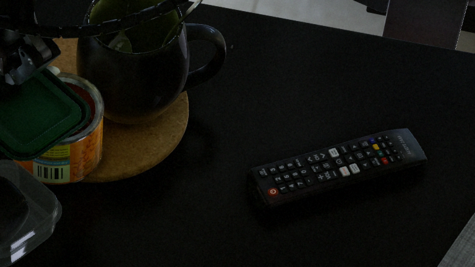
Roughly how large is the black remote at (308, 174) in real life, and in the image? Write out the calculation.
True size ≈ 17.3 cm
Edges: (247, 192), (418, 142)
Apparent size = √((418 - 247)² + (192 - 142)²) = 178 px
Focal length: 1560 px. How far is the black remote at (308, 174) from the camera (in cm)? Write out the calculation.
Distance = focal length × true size / apparent size = 1560 × 17.3 / 178 = 151.6 cm
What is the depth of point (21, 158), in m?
1.329
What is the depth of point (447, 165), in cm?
148.8
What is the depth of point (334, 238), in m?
1.422
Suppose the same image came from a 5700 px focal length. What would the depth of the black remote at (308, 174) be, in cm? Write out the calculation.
Distance = focal length × true size / apparent size = 5700 × 17.3 / 178 = 554.0 cm
